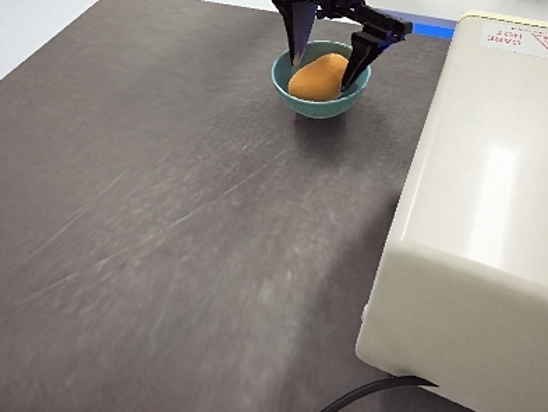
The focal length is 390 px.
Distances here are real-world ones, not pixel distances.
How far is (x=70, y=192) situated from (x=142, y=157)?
0.090m

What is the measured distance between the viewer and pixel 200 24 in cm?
64.3

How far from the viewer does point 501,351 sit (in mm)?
192

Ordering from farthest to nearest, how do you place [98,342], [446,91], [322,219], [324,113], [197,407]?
[324,113], [322,219], [98,342], [197,407], [446,91]

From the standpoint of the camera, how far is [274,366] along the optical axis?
0.344m

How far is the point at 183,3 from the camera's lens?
0.685m

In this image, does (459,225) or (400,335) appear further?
(400,335)

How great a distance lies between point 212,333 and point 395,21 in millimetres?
339

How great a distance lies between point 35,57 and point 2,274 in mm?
385

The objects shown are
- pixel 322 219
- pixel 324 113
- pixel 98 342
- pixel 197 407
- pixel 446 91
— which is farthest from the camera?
pixel 324 113

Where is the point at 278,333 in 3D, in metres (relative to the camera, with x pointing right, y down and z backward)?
(0.004, 0.111, -0.359)

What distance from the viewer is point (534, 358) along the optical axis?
18.3 centimetres

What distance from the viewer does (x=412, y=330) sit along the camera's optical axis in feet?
0.718

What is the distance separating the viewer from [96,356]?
0.363 meters

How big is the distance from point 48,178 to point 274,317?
1.068ft

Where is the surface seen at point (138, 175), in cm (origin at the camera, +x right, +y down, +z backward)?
(-16.0, -3.8, -47.4)

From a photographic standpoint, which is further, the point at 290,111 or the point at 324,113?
the point at 290,111

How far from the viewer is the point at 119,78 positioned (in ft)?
1.901

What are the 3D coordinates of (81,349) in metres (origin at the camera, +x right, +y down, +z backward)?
(-0.170, 0.126, -0.368)

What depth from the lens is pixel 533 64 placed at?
223mm

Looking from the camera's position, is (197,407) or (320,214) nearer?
(197,407)

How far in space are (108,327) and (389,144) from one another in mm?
355

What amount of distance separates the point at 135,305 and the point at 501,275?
0.325 m
